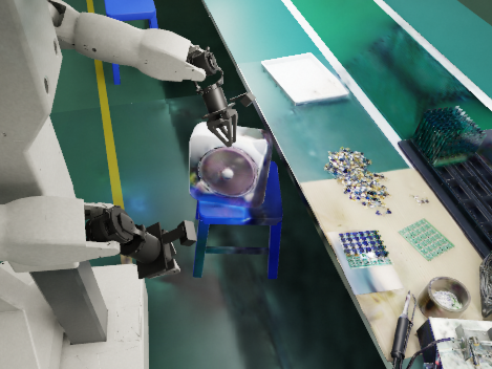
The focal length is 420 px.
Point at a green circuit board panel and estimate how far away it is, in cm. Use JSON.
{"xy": [422, 222], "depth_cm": 115.6}
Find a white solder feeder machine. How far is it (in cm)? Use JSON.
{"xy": [487, 352], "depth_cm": 84.0}
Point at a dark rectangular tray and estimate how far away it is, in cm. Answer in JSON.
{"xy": [461, 198], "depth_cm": 120.8}
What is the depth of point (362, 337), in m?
1.736
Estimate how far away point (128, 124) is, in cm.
256.7
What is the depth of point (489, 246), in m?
1.098
